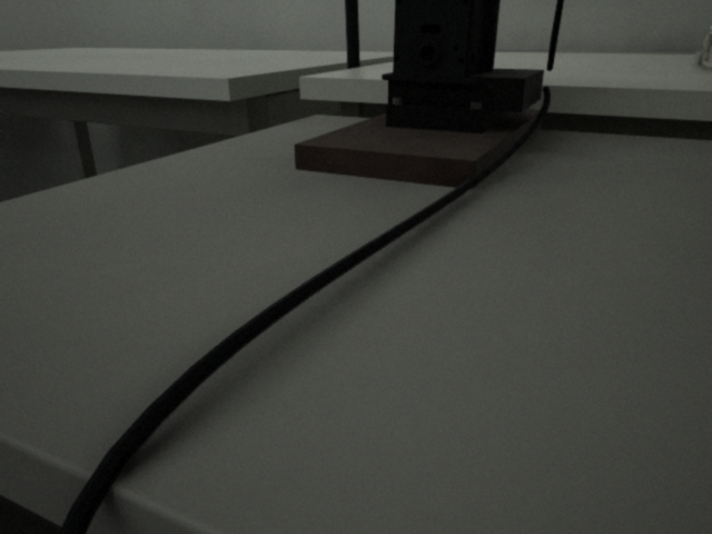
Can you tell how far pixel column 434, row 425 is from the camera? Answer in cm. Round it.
15
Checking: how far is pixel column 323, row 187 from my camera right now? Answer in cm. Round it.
36
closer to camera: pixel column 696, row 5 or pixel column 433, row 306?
pixel column 433, row 306
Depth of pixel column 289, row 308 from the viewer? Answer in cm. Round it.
18
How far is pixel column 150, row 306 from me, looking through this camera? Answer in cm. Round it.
21
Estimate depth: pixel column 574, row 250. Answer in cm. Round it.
26
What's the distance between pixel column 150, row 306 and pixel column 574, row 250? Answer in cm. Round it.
18
